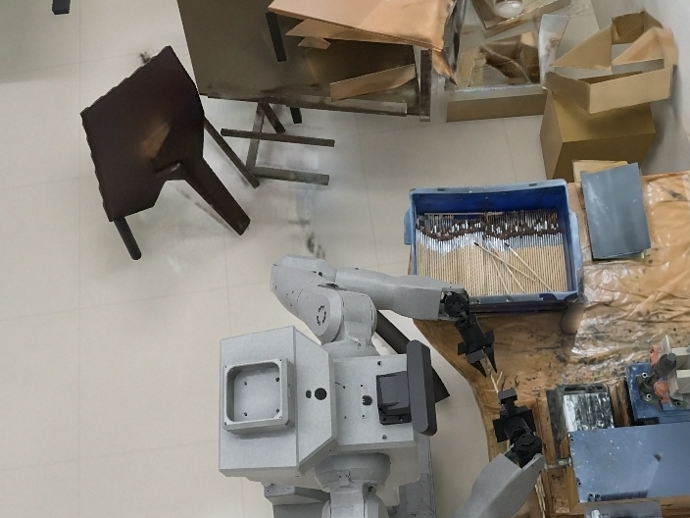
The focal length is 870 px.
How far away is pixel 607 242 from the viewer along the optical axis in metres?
2.494

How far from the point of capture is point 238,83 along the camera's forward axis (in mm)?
3272

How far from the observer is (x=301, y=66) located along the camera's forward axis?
3289 mm

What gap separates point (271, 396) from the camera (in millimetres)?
1624

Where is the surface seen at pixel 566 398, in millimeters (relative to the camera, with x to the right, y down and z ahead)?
(538, 340, 2119)

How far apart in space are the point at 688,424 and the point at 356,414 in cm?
70.6

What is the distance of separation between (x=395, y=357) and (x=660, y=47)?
6.301 ft

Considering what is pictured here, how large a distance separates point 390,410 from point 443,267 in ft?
3.008

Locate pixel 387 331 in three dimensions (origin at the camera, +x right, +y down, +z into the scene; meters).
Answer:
(0.158, 0.268, 3.228)

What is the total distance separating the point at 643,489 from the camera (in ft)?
5.827

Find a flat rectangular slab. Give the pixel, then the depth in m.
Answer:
(615, 258), 2.485 m

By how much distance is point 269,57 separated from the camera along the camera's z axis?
3.315m

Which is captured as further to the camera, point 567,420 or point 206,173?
point 206,173

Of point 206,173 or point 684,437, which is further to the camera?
point 206,173

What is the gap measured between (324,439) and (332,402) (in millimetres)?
71

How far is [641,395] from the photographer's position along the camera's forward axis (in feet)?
6.061

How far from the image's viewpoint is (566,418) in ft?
6.905

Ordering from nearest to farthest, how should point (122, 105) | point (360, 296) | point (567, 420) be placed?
point (360, 296), point (567, 420), point (122, 105)
